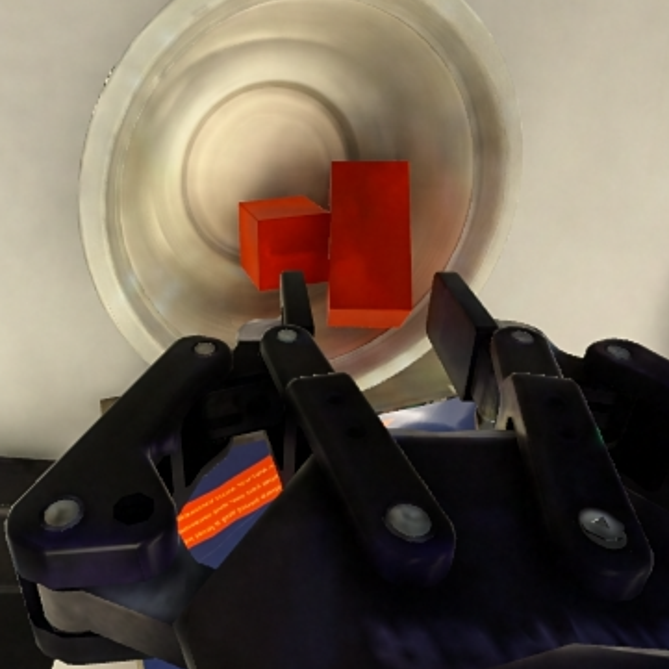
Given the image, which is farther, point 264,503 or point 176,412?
point 264,503

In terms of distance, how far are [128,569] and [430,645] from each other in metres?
0.040

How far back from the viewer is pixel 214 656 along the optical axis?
66 mm

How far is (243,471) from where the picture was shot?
0.774ft

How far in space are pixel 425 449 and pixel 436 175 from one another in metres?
0.156

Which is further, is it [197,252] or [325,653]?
[197,252]

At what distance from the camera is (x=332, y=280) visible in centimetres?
20.2

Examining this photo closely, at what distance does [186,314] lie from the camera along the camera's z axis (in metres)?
0.210

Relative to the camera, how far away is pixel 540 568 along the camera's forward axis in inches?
3.18

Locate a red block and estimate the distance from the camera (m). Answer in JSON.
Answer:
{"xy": [378, 202], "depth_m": 0.208}

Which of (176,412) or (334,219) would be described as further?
(334,219)

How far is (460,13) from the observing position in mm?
170

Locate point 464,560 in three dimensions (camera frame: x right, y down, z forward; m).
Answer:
(0.017, 0.030, 0.081)

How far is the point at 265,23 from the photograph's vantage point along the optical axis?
182 mm

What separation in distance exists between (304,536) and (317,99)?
0.605 ft

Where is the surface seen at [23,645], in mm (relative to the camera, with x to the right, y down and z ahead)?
(-116, 115, 200)

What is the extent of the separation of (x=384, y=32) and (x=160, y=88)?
0.264 ft

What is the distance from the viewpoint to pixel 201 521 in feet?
0.783
